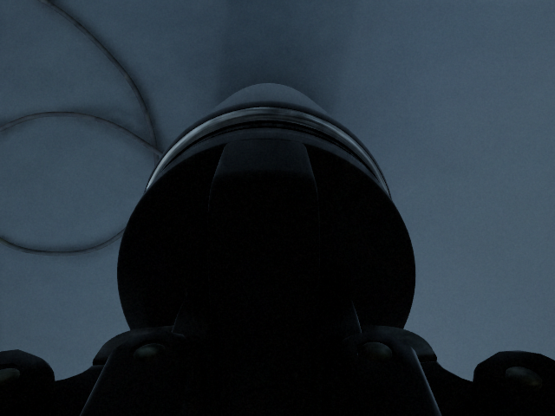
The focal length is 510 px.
* **point (258,393) camera distance:** 3.7 inches
* **camera depth of point (334,282):** 4.1 inches
* **measured depth of point (2,229):** 15.7 inches
* **depth offset point (69,22) relative to point (260,168):** 10.6 inches
* **point (455,279) camera range:** 15.9 inches
* **Euclidean point (2,229)–point (69,22):** 6.6 inches
